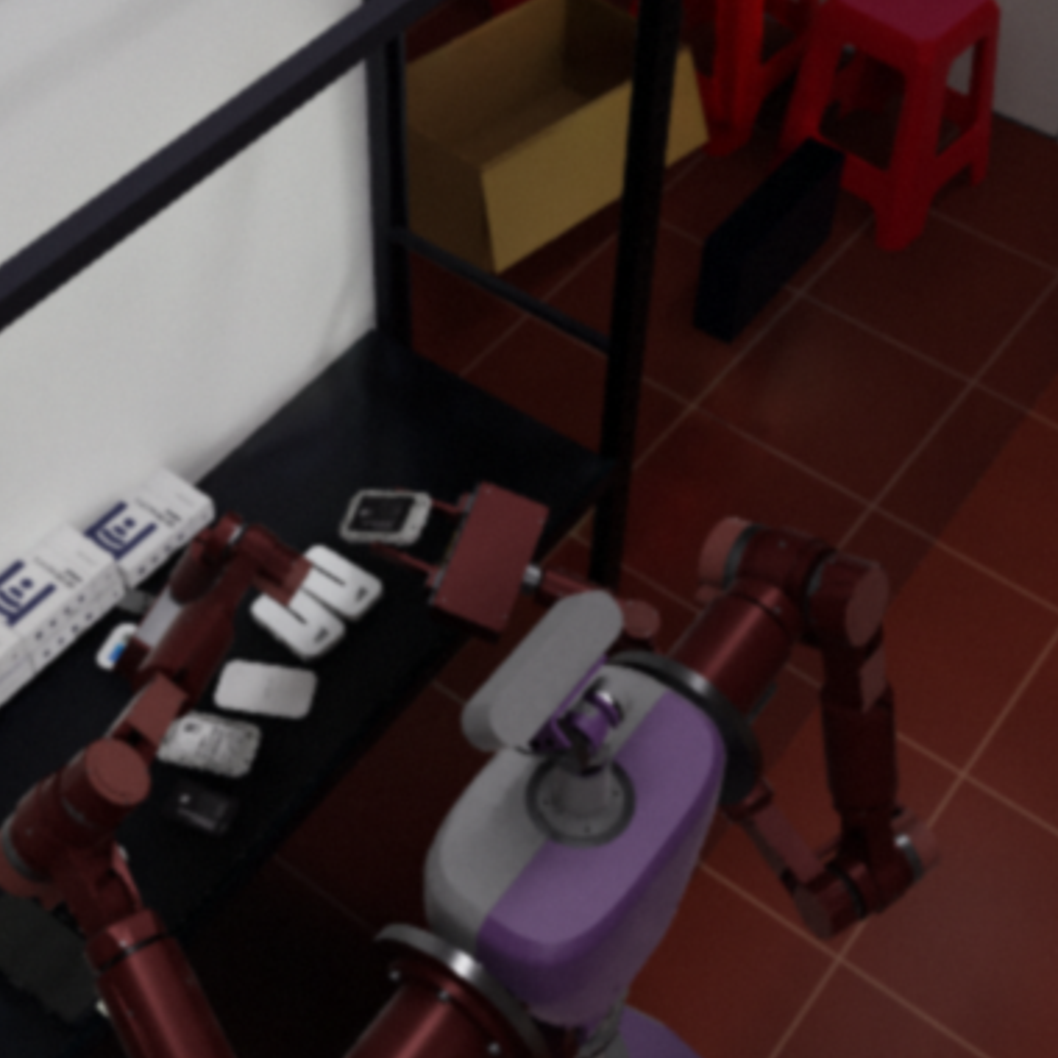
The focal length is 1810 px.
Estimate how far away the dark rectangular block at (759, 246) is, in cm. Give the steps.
Physical span ≈ 46.4 cm
Opposite edges: (693, 318), (846, 154)
Span in pixels = √((846 - 693)² + (318 - 154)²) = 224 px
Depth = focal length · physical span / span in pixels = 1810 · 46.4 / 224 = 374.9 cm
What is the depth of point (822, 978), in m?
2.72
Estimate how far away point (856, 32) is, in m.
3.63
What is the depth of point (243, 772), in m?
1.98
